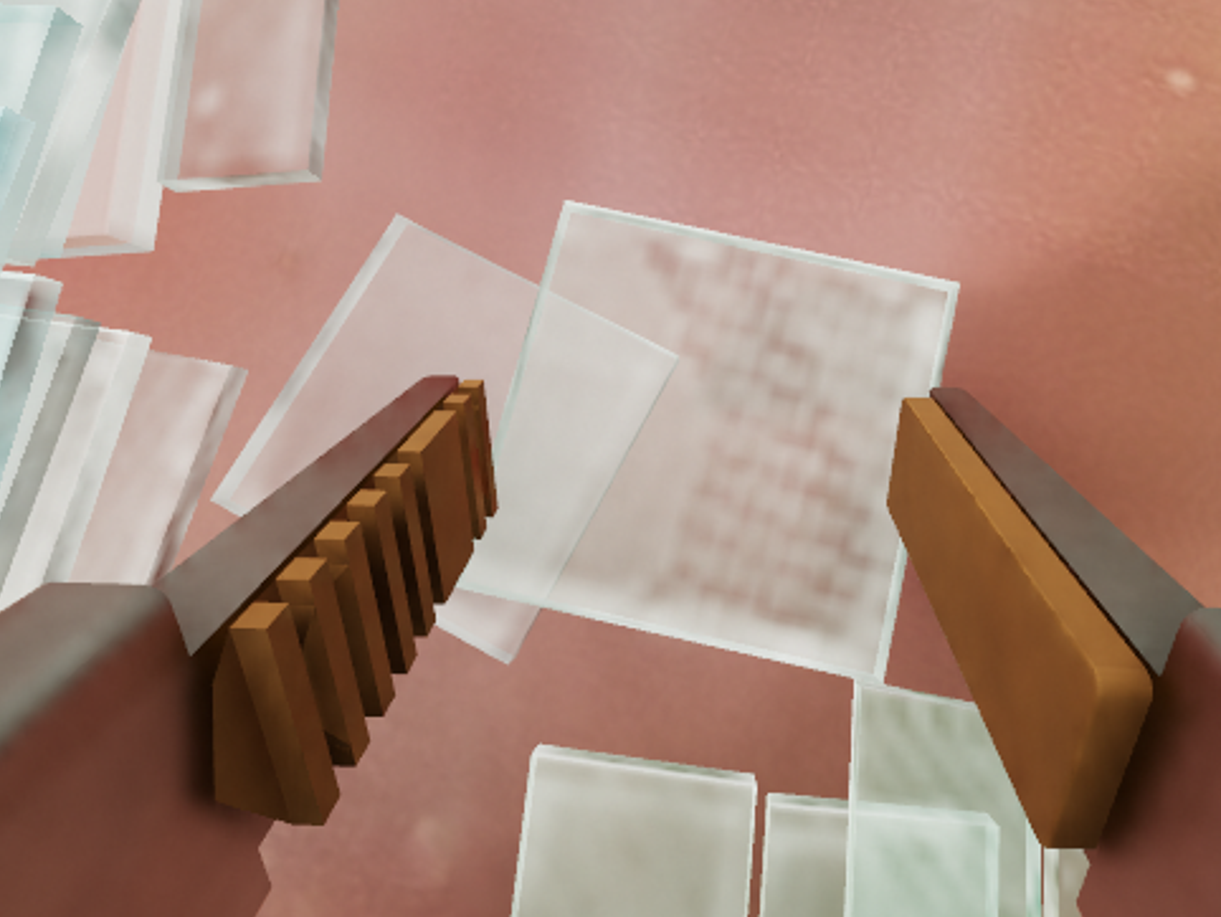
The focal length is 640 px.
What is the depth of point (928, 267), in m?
0.103
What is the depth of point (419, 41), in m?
0.109
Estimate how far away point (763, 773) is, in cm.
9.1
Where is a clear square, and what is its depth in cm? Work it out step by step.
Location: (761, 416)
Opposite edges: (669, 635), (752, 240)
Apparent size = sqrt((752 - 669)^2 + (635 - 240)^2) = 404 px
Actual size ≈ 4.7 cm
Depth = focal length * actual size / apparent size = 640 * 4.7 / 404 = 7.4 cm
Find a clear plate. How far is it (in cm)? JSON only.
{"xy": [107, 8], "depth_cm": 9.2}
